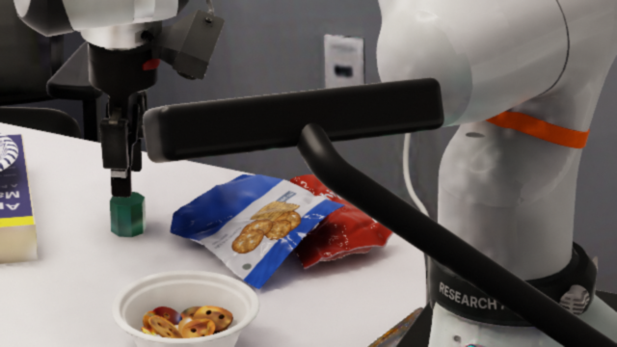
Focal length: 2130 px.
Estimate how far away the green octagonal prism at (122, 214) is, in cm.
236.7
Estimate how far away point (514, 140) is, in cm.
168.5
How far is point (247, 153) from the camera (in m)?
3.807
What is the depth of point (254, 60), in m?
3.724
